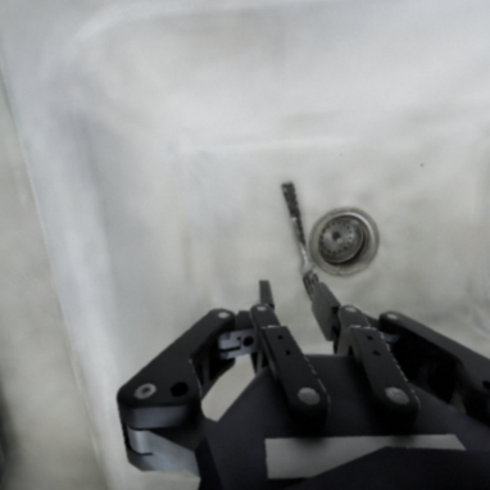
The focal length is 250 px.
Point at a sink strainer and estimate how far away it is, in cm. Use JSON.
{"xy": [339, 240], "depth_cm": 42.3}
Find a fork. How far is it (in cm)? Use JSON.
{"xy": [305, 270], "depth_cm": 40.7}
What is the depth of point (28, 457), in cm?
25.0
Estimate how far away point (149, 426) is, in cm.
7.0
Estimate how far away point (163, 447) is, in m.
0.069
